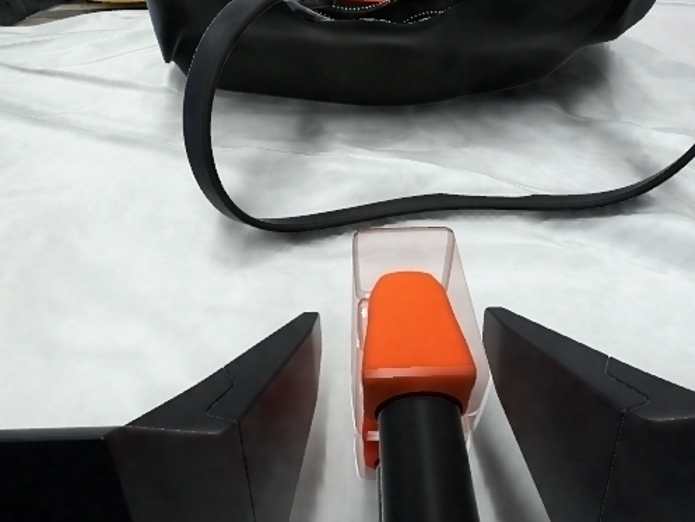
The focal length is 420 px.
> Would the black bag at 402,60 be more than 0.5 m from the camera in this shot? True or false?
false
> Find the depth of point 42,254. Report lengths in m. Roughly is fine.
0.19 m
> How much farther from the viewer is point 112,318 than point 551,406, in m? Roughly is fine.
0.09 m
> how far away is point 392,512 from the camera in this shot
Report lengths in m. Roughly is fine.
0.07 m
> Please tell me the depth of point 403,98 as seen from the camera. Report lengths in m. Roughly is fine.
0.27 m
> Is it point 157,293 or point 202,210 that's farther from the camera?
point 202,210
